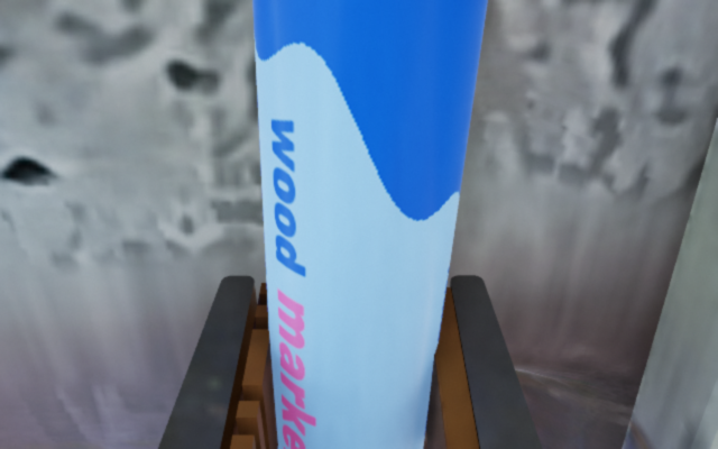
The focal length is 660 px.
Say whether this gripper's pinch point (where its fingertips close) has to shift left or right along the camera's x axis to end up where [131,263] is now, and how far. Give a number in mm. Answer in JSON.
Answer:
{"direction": "left", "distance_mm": 33}

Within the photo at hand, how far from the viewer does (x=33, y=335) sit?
106 millimetres

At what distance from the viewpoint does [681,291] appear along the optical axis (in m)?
0.10

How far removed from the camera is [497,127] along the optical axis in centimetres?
10.1

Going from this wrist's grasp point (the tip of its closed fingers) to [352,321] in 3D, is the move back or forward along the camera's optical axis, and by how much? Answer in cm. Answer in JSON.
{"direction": "back", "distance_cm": 2.3}

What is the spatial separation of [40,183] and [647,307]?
0.311 ft

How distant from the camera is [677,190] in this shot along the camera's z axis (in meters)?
0.10

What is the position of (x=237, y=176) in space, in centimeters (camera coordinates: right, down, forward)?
(-1.7, -0.7, 9.2)

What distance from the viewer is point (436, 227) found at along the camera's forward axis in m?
0.06

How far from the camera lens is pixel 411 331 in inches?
2.52

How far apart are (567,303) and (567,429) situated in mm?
48

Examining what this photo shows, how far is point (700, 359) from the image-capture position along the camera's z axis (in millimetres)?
94

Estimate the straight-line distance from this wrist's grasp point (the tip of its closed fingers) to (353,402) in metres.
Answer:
0.02

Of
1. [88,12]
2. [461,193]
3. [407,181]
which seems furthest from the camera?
[461,193]

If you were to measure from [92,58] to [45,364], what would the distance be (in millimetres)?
55

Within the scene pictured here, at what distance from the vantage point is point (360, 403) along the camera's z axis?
2.65 inches

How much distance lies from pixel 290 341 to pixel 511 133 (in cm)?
5.3

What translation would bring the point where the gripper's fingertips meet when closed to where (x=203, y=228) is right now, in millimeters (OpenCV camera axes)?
(-22, -12, 11)

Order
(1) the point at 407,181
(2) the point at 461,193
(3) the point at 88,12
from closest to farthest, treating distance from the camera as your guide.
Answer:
(1) the point at 407,181 → (3) the point at 88,12 → (2) the point at 461,193

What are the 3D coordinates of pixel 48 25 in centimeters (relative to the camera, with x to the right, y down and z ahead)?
(-3.7, -2.4, 7.9)

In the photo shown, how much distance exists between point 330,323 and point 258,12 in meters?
0.03

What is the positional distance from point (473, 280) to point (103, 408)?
73 mm

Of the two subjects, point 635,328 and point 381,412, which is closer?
point 381,412

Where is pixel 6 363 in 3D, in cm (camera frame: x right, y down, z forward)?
(-5.9, 2.3, 11.0)

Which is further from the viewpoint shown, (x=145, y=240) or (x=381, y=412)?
(x=145, y=240)

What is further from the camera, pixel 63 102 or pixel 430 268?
pixel 63 102

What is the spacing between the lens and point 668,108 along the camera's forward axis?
8.8 cm
